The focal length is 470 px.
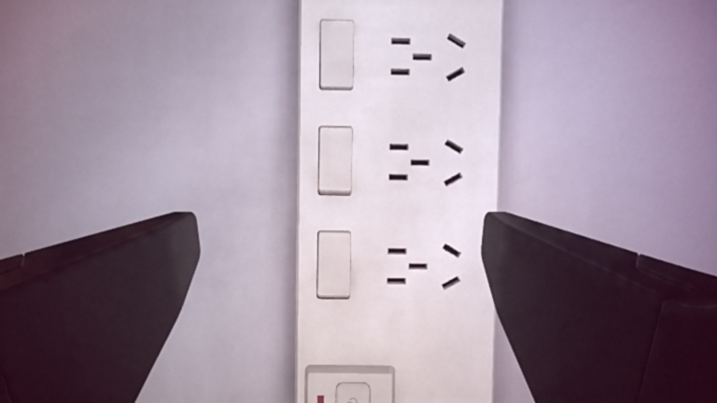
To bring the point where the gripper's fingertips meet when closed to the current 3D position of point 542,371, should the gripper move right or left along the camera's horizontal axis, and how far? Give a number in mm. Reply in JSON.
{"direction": "right", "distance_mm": 32}

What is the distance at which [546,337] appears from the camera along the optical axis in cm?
7.2

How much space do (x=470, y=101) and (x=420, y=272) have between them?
76 mm

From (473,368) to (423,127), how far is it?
0.348 feet

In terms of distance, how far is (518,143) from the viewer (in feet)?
0.744

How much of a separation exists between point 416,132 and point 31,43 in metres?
0.186

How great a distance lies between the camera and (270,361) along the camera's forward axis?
22.9cm

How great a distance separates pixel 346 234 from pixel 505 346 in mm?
100

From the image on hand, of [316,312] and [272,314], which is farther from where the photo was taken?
[272,314]

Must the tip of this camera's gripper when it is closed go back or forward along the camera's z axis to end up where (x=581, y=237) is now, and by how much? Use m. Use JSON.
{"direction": "back", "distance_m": 0.026}

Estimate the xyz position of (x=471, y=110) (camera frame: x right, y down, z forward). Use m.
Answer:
(0.048, -0.039, 0.200)

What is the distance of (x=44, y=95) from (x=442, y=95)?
0.186 meters

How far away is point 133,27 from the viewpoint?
222 mm

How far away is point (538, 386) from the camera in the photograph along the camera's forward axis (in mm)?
75

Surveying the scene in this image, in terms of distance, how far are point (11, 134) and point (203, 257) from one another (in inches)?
4.22

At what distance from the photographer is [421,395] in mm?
204

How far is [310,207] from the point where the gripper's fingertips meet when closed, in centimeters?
10.1

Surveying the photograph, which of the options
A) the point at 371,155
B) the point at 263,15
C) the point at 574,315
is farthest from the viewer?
the point at 263,15

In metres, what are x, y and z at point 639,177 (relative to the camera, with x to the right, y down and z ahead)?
(0.136, -0.012, 0.228)

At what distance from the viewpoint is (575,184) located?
0.748ft

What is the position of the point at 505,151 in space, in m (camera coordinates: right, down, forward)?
(0.071, -0.024, 0.227)

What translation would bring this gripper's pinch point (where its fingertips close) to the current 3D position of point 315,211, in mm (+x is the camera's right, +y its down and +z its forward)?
(-15, -4, 100)

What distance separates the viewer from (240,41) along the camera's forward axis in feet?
0.732

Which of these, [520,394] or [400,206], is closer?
[400,206]

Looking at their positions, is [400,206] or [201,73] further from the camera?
[201,73]

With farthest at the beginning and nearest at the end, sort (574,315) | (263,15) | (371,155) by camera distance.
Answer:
(263,15)
(371,155)
(574,315)

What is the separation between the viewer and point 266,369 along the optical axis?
229 millimetres
